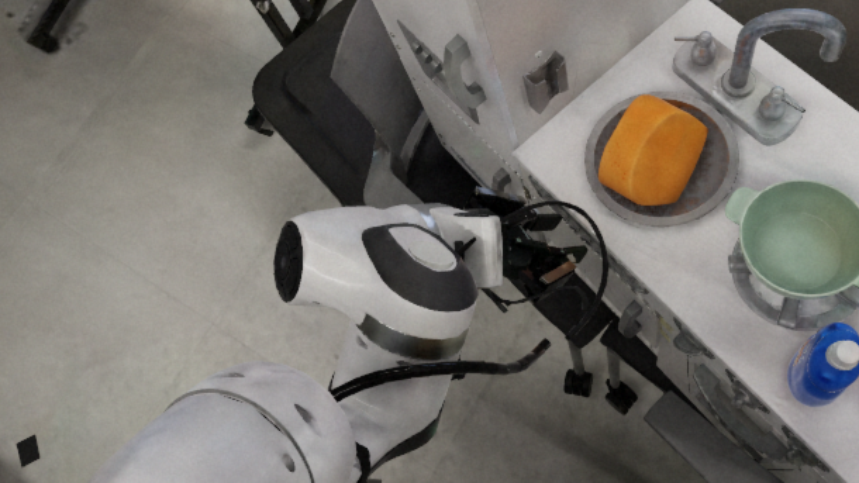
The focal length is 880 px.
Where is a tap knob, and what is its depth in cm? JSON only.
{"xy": [699, 49], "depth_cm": 98.1}
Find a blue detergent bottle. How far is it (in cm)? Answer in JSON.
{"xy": [817, 392], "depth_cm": 79.6}
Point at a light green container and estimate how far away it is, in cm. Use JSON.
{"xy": [794, 221], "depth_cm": 89.7}
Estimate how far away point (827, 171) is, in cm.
94.2
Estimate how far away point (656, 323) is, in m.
1.048
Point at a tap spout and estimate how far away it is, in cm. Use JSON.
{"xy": [801, 19], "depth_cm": 84.1}
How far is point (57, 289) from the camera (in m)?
2.114
